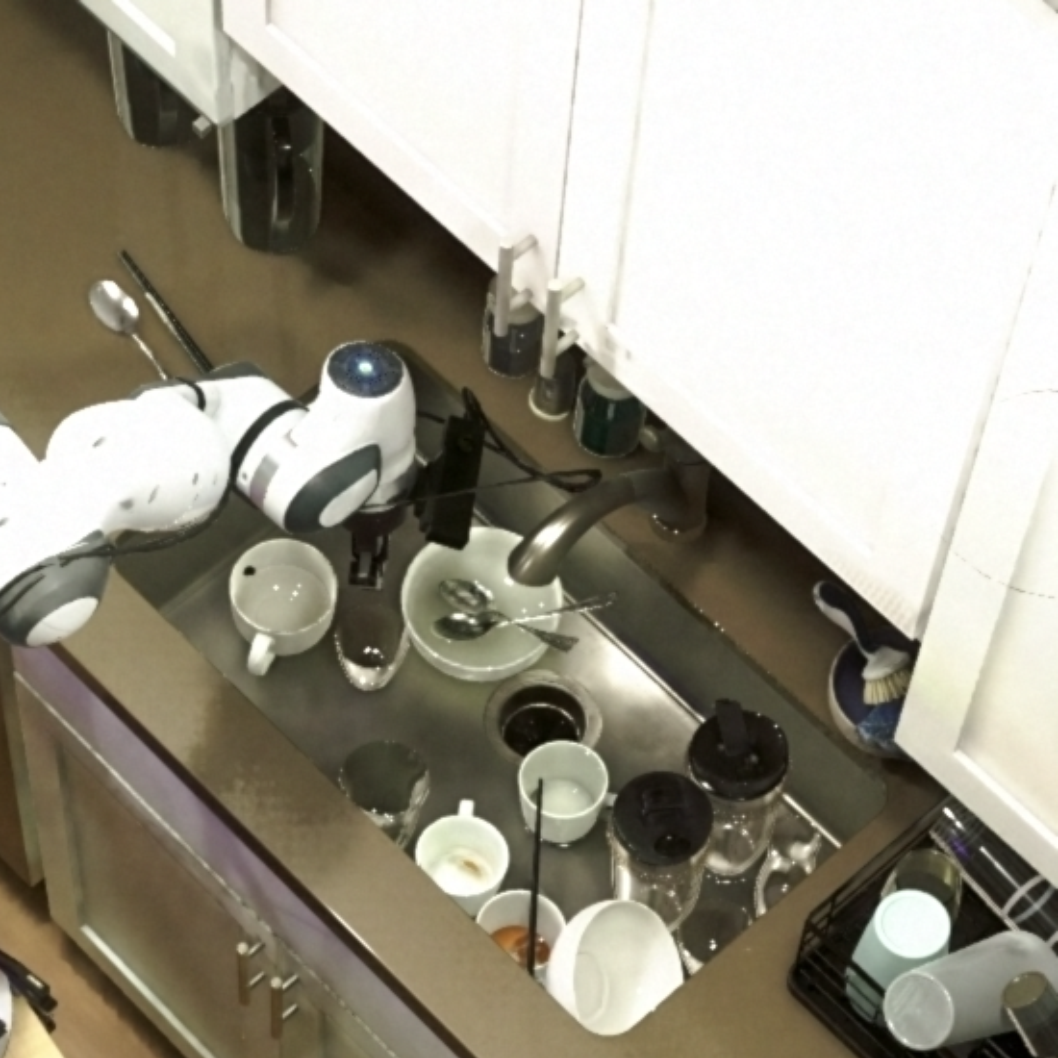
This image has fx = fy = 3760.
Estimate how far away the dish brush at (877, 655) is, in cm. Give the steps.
Actual size ≈ 11.5 cm
Edges: (848, 594), (898, 698)
Size in the image = √((898 − 848)² + (698 − 594)²) = 115 px
Depth = focal length × actual size / size in the image = 3760 × 11.5 / 115 = 376.0 cm
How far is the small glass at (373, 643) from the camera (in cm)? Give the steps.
Actual size ≈ 7.8 cm
Edges: (356, 608), (390, 677)
Size in the image = √((390 − 356)² + (677 − 608)²) = 77 px
Depth = focal length × actual size / size in the image = 3760 × 7.8 / 77 = 380.9 cm
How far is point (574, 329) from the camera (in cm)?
310.6
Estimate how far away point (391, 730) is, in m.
3.84
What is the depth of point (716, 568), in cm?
370.7
